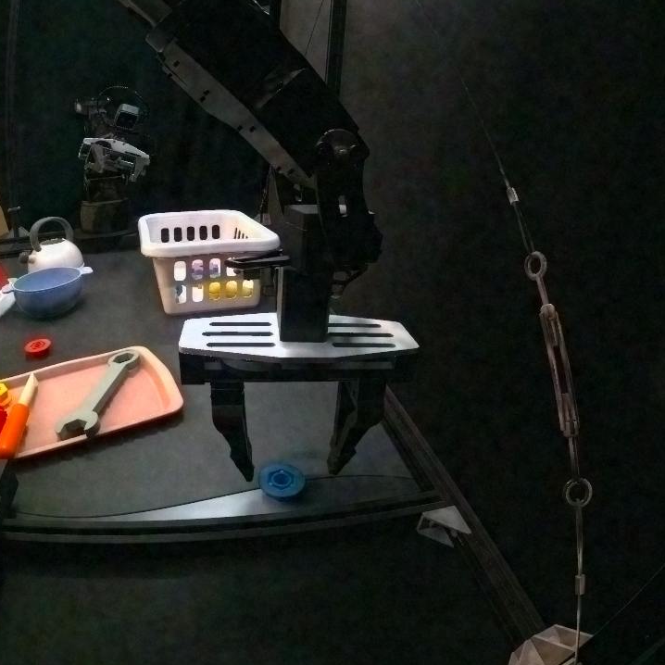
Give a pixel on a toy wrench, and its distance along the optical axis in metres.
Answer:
(93,408), 0.338 metres

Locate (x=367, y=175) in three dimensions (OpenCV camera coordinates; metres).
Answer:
(0.043, -0.188, 0.478)

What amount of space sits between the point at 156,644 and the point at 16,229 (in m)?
1.221

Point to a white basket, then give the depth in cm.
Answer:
(164, 256), 51.1 cm

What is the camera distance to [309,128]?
0.608 ft

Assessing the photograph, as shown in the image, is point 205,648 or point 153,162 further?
point 153,162

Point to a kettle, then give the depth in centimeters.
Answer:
(43, 255), 65.8 centimeters

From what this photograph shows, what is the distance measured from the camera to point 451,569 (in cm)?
25.7

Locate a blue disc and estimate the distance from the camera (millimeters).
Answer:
(279, 476), 311 millimeters

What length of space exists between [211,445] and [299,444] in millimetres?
79

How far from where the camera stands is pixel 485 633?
0.685 feet

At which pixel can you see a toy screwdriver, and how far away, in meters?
[6, 446], 0.256 meters

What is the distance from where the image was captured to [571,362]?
0.209 m

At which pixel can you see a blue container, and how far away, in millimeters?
(32, 294), 498 millimeters

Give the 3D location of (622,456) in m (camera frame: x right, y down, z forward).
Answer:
(0.148, 0.058, 0.170)

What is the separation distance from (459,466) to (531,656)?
0.167 meters

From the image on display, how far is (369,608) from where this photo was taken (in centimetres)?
22.5

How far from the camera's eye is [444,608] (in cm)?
22.7

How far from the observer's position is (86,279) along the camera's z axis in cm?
70.5

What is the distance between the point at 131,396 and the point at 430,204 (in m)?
0.343

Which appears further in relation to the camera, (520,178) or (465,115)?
(465,115)

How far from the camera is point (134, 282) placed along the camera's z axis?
0.701 metres
